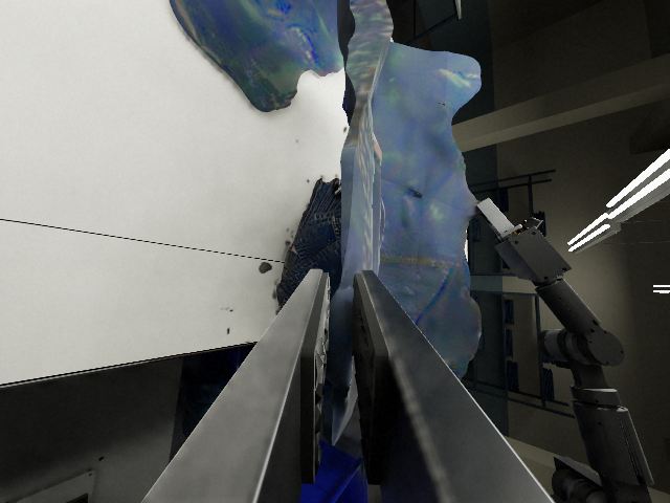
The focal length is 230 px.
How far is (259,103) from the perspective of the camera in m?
0.469

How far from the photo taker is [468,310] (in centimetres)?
44.2

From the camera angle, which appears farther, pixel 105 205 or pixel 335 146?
pixel 335 146

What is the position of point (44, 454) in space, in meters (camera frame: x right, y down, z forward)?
(-0.720, 0.502, 0.574)

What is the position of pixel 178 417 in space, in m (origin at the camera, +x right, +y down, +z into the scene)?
(-0.728, 0.772, 1.078)

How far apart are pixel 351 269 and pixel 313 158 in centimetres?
58.9

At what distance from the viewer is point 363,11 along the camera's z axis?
13.5 cm

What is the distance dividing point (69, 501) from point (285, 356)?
104.1cm

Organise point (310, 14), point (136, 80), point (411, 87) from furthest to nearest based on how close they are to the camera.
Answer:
point (310, 14) → point (411, 87) → point (136, 80)

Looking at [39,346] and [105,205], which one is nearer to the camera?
[39,346]

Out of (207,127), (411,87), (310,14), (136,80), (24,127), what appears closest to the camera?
(24,127)

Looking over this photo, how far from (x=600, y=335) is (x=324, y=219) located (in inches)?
20.89

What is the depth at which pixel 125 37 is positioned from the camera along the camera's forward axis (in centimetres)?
31.9

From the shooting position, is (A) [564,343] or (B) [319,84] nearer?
(A) [564,343]

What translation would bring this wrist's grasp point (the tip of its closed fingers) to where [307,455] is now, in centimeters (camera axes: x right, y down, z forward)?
(-0.6, 1.2, -4.3)

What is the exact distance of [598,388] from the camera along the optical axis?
39.8cm

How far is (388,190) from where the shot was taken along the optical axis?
0.422 meters

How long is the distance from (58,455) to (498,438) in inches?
41.25

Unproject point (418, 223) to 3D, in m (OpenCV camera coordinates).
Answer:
(0.157, -0.052, 0.438)

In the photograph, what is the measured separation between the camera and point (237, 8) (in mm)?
414

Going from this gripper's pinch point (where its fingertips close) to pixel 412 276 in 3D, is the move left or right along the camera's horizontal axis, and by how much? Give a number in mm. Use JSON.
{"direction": "right", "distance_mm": 134}

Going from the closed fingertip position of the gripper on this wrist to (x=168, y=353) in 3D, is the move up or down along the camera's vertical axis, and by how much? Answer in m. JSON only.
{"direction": "down", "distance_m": 0.133}

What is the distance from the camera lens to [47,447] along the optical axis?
57.9 centimetres

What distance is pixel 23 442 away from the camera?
1.807 feet

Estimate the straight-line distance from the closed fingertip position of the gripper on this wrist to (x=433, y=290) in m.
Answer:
0.390

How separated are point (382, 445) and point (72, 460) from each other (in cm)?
104.3

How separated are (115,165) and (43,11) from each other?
0.169m
